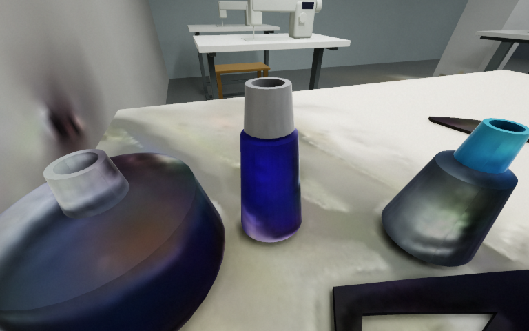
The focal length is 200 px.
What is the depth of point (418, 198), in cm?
15.6
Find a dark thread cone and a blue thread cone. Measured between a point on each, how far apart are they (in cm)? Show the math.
Dark thread cone: pixel (463, 184), depth ≈ 13.2 cm
Blue thread cone: pixel (262, 183), depth ≈ 13.8 cm
Gap in the image plane ≈ 13.0 cm
Depth gap = 13.8 − 13.2 = 0.6 cm
Distance = √(gap in the image plane² + depth gap²) = √(13.0² + 0.6²) = 13.0 cm
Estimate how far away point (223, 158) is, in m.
0.278
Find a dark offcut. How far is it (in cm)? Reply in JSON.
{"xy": [454, 123], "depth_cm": 35.5}
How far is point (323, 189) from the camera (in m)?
0.231
